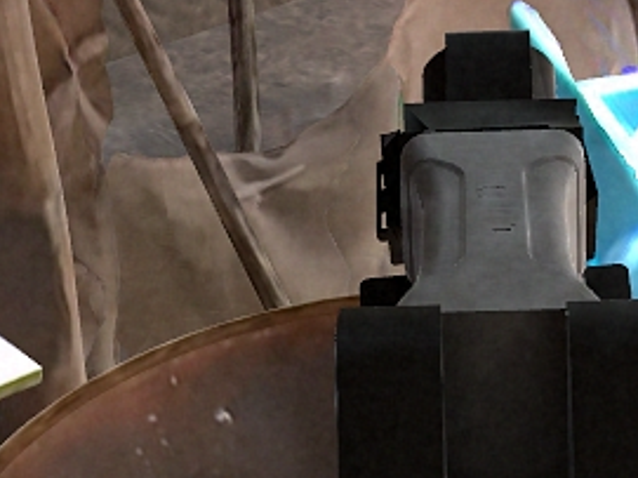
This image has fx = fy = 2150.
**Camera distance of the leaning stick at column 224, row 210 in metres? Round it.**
1.8

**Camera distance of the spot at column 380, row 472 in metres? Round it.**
0.6

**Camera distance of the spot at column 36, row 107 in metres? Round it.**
1.7

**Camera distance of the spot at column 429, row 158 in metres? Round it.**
0.7

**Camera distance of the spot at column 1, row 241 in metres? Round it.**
1.7

